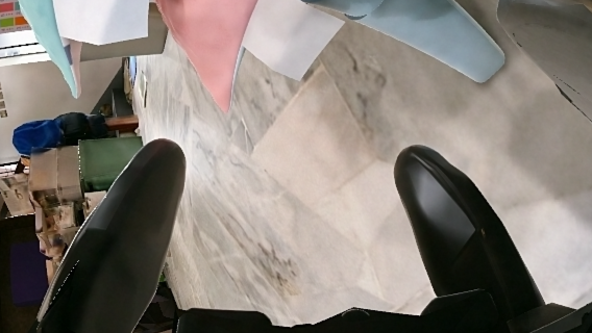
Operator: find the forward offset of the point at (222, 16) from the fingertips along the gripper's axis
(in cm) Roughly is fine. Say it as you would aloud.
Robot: nine centimetres
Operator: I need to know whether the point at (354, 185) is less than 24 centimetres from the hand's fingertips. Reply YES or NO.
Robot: NO
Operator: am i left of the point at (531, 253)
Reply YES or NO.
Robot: YES
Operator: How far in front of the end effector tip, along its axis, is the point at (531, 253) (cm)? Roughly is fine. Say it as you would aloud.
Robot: six centimetres
